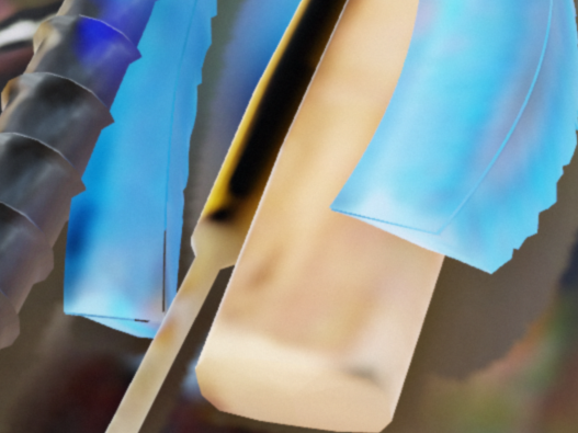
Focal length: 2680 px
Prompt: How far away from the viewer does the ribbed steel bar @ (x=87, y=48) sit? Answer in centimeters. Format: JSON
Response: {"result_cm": 47.2}

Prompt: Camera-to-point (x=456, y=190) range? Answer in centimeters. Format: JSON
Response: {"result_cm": 41.6}

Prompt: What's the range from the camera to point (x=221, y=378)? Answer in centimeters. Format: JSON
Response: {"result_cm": 42.9}

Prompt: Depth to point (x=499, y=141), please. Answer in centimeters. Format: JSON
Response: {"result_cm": 42.3}

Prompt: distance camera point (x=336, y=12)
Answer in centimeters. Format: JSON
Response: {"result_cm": 48.1}

